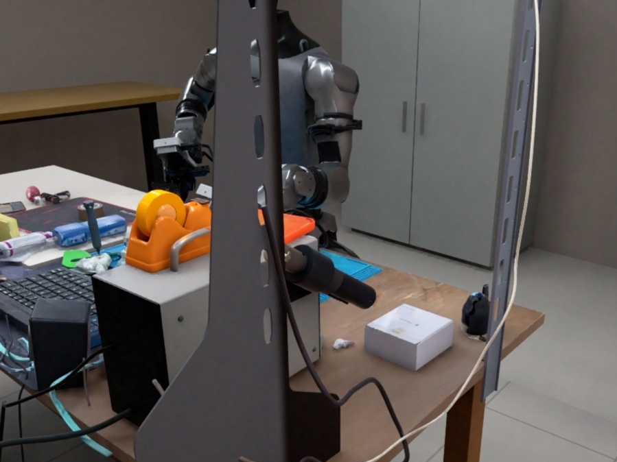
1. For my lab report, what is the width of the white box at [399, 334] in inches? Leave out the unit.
4.2
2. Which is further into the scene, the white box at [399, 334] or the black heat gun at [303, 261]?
white box
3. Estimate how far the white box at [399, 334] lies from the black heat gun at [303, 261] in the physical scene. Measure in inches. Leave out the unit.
7.8
